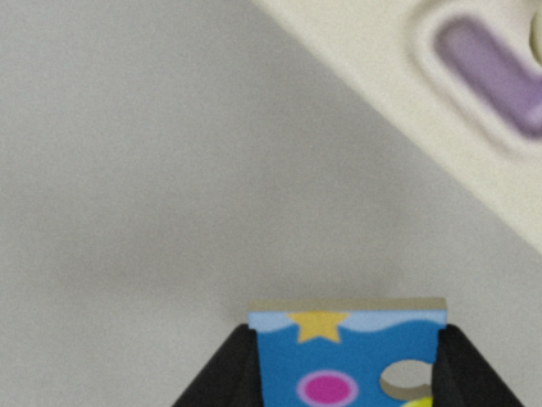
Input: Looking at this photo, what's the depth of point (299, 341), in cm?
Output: About 10.7 centimetres from the camera.
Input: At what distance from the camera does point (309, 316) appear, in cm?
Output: Roughly 10.5 centimetres.
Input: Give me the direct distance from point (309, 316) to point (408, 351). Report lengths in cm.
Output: I get 1.6 centimetres.
